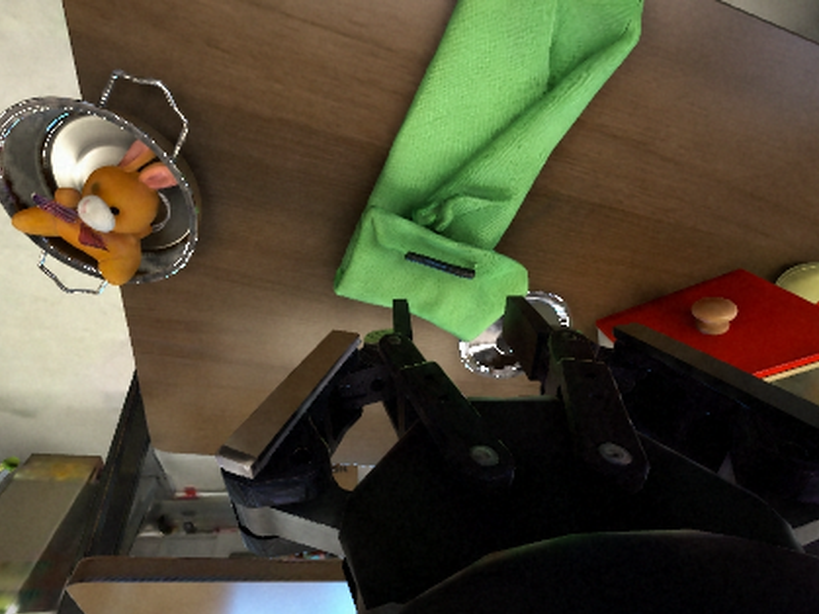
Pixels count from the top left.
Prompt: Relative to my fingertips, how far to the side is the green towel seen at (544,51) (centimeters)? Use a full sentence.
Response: To line the gripper up with the green towel, it needs to move 4.7 cm right.

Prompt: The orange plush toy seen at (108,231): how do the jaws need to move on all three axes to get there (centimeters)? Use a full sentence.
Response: Relative to the jaws and in their own frame, the orange plush toy seen at (108,231) is 19.1 cm left, 3.0 cm up and 4.0 cm forward.

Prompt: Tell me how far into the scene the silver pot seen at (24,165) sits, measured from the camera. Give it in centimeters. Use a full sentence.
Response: Measured from the camera, the silver pot seen at (24,165) is 18.7 cm away.

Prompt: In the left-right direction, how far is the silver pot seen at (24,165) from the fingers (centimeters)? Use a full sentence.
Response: To line the gripper up with the silver pot seen at (24,165), it needs to move 23.0 cm left.

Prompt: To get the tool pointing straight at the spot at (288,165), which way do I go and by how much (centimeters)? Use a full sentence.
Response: For the TCP to aim directly at the spot at (288,165), the required in-plane correction is 9.3 cm left and 6.3 cm up.

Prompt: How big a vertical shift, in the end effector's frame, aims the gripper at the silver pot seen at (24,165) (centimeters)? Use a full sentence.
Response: The gripper's vertical error to the silver pot seen at (24,165), expressed in its own frame, is 6.4 cm up.

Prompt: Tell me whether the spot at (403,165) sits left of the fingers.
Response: Yes.

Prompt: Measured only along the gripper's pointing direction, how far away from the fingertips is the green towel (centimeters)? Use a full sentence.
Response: Looking down the gripper's axis, the fingertips are behind the green towel by 7.0 cm.

